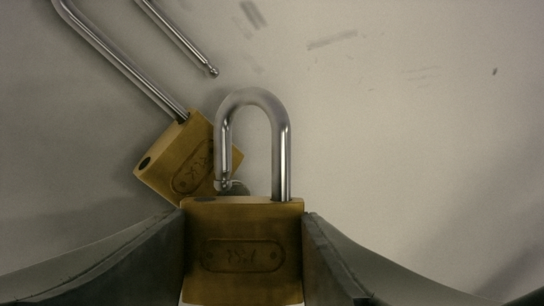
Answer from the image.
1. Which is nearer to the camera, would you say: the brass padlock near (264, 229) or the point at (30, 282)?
point at (30, 282)
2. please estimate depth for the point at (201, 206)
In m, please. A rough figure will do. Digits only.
0.12
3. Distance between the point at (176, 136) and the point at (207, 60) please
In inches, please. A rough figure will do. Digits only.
1
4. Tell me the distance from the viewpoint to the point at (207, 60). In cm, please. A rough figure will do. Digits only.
14
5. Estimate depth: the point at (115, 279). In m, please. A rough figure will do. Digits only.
0.07
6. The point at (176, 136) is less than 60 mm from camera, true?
No.
